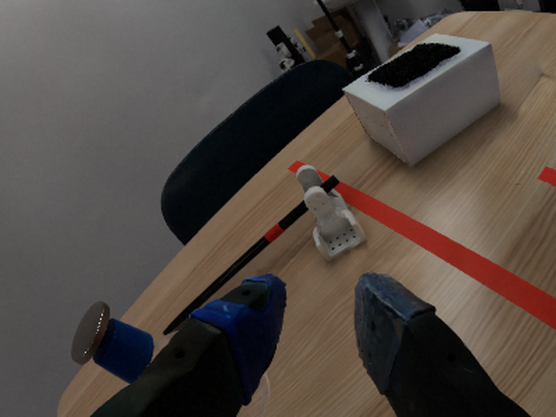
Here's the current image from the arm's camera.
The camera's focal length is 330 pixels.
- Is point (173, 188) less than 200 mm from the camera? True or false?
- False.
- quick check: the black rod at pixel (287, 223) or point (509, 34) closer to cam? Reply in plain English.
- The black rod at pixel (287, 223), by the look of it.
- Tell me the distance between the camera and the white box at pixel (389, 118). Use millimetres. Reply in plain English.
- Looks like 298 mm.
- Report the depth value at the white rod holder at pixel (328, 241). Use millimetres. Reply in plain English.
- Estimated at 330 mm.
